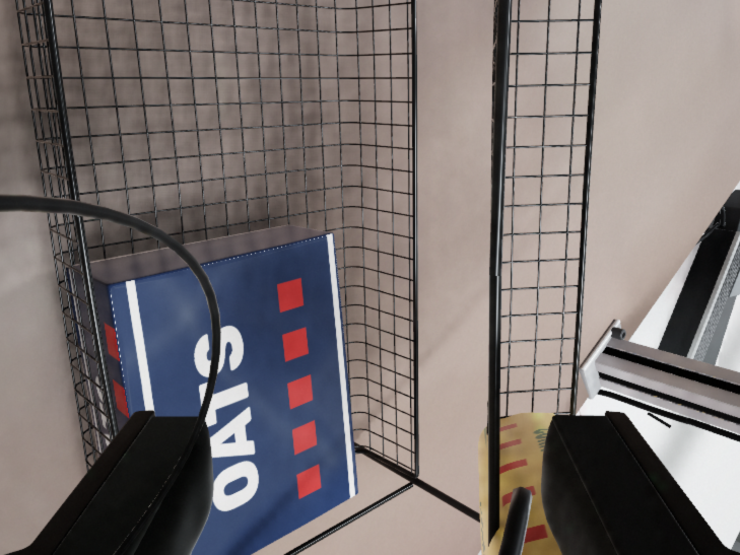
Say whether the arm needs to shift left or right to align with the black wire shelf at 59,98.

left

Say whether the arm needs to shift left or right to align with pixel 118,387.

left

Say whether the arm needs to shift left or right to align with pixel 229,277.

left

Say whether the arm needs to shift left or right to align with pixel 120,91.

left

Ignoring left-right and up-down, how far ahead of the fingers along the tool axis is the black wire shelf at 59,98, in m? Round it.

0.11 meters

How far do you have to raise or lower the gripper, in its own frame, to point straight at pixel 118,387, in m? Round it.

down 0.05 meters

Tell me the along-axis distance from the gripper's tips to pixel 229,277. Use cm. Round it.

16 centimeters

